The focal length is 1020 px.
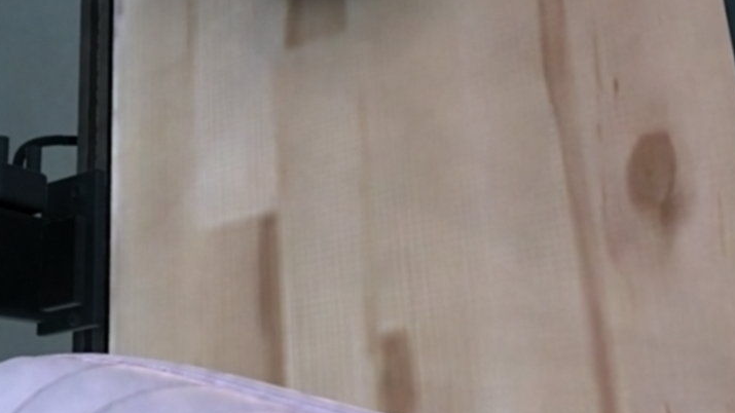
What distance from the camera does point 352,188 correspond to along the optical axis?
0.40 m

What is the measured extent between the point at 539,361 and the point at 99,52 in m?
0.27

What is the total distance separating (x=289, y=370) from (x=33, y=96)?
5.027 ft

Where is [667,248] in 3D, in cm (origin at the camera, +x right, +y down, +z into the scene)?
(9.8, 1.4, 33.2)

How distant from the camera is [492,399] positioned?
0.35 metres

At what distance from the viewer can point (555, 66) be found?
0.37 meters

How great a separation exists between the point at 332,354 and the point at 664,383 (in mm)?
128

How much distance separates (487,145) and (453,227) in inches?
1.29

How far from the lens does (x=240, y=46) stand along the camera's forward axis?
17.74 inches

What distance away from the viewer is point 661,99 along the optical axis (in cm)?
34.3

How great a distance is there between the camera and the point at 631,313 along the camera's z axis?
334 mm

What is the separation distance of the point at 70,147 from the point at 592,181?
149.6 centimetres

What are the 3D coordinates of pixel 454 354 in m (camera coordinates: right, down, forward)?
(0.031, 0.053, 0.365)

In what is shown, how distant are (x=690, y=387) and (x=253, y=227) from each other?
0.619 ft

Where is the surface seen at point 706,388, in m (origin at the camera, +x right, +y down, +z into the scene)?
(0.106, 0.057, 0.317)

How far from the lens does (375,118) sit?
1.326ft

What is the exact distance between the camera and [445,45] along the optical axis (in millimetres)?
394

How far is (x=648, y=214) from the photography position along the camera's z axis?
0.34 meters
